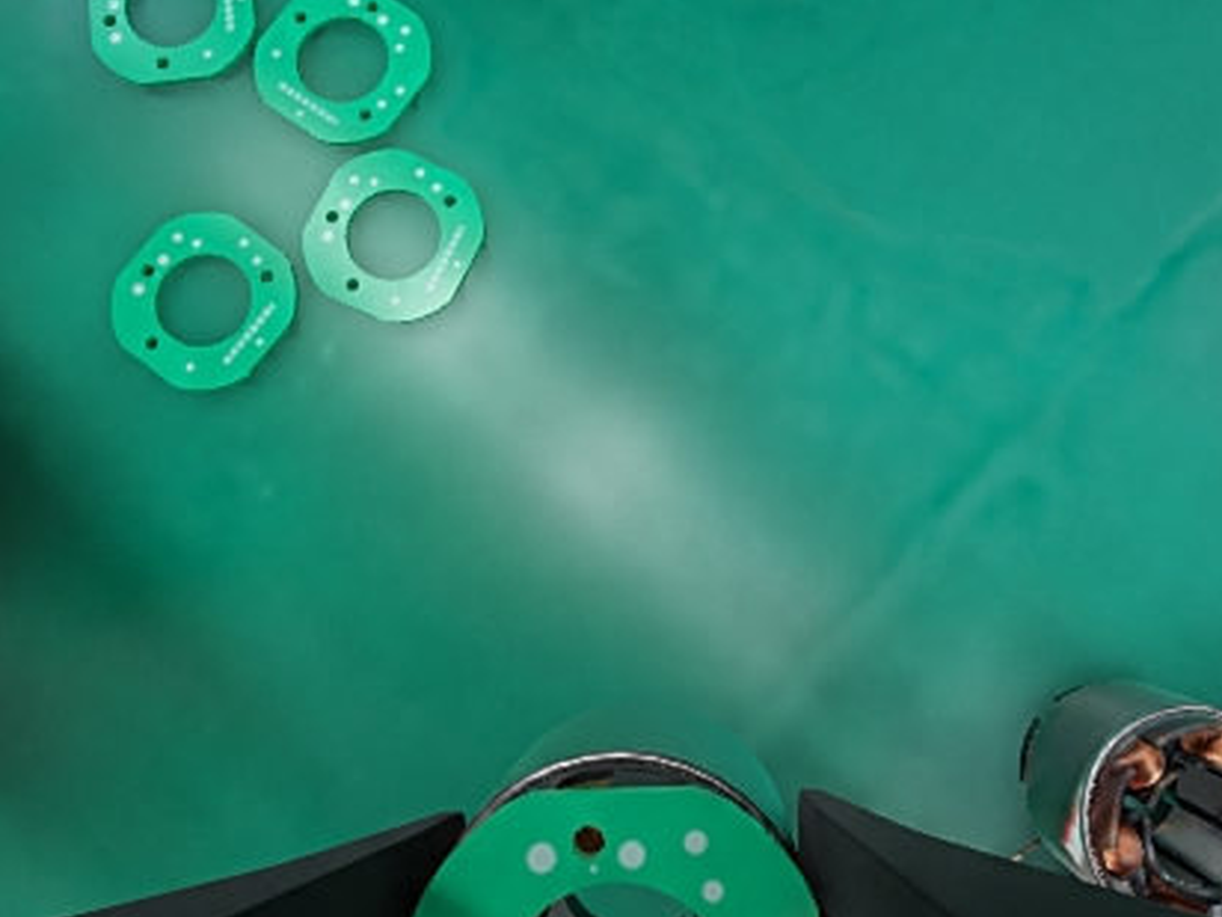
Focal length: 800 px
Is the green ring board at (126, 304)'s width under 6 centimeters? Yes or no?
Yes
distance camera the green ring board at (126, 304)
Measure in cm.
Approx. 19.2 centimeters
